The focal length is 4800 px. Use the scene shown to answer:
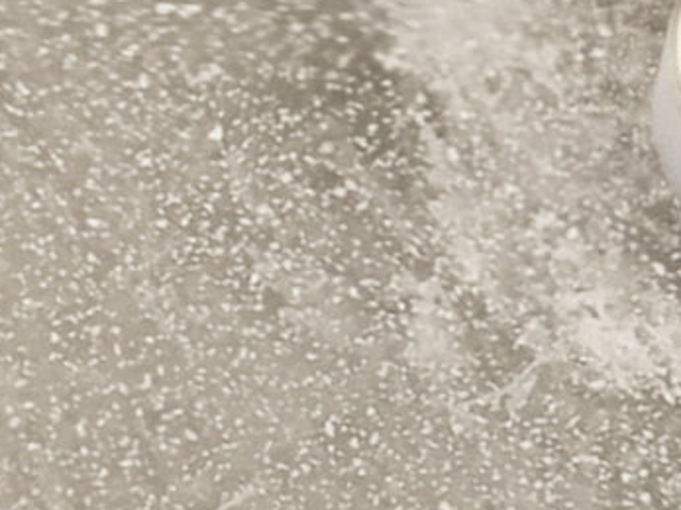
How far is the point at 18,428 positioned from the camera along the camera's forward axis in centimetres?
128.8

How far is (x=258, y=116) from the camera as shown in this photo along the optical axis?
1.322 metres

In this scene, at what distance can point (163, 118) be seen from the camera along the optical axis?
1320mm

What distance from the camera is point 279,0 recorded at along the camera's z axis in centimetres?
133.4

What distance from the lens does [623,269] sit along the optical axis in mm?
1311

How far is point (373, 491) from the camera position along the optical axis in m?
1.286

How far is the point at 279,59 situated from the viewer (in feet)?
4.357
